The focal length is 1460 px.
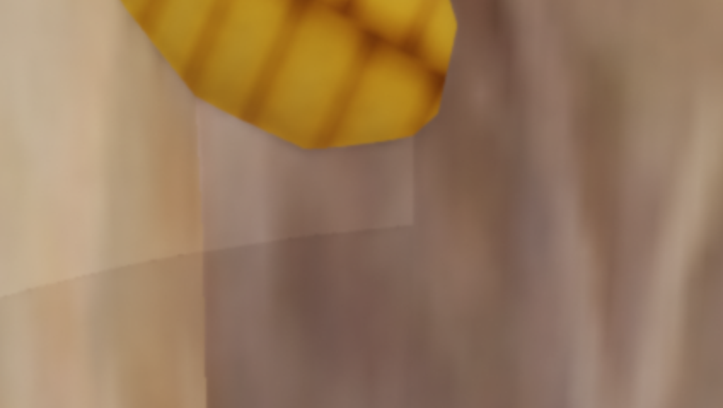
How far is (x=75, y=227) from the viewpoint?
0.319ft

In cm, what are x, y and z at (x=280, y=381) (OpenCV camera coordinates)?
(-0.6, 1.2, 10.2)

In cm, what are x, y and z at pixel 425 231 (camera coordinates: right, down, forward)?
(0.4, 0.2, 10.2)

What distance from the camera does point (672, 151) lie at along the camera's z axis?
9.5 cm

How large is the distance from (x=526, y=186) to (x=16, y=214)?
34 mm

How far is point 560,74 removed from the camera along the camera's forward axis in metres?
0.10

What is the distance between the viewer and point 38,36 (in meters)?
0.10

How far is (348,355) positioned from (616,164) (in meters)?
0.02

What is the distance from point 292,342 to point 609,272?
0.02 meters

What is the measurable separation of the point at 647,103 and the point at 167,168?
33 millimetres

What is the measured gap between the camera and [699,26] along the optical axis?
0.09 meters

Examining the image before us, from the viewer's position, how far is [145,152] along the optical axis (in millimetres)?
100

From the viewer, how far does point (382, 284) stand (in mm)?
103

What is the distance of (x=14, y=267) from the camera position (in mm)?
95

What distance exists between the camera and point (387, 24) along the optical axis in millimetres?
101

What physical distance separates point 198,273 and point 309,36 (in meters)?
0.02

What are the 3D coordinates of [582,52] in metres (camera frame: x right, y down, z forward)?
(0.015, -0.010, 0.098)
